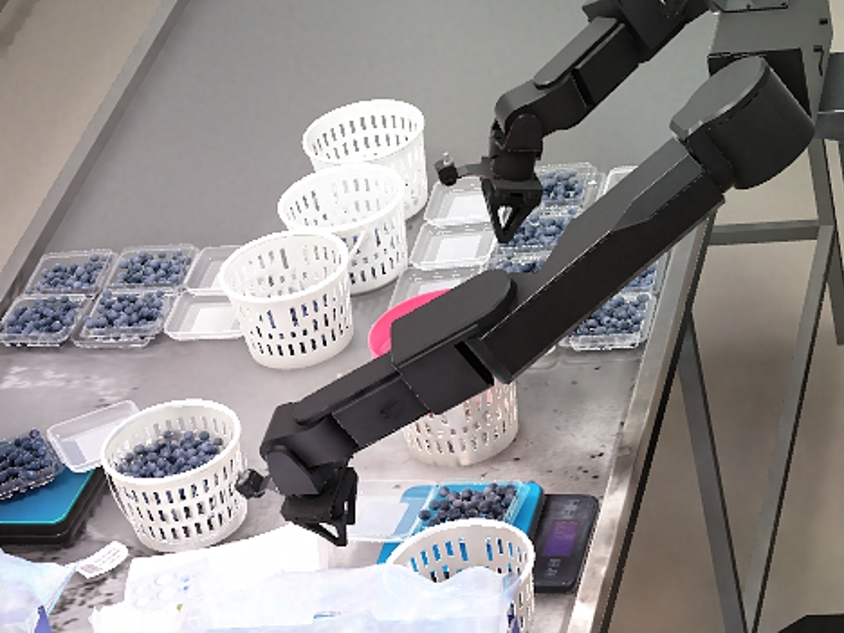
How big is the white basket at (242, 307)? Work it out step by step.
True span ≈ 15.9 cm
Opposite edges: (232, 307), (349, 292)
Span in pixels = √((349 - 232)² + (307 - 292)²) = 118 px
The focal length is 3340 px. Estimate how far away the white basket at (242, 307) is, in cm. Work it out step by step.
Distance from the camera = focal length × true span / span in pixels = 3340 × 15.9 / 118 = 450.1 cm
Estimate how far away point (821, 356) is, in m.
5.931
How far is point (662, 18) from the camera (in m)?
4.470
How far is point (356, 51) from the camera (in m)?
5.337
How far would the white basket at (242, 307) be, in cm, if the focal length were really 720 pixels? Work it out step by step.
Distance from the camera = focal length × true span / span in pixels = 720 × 15.9 / 118 = 97.0 cm
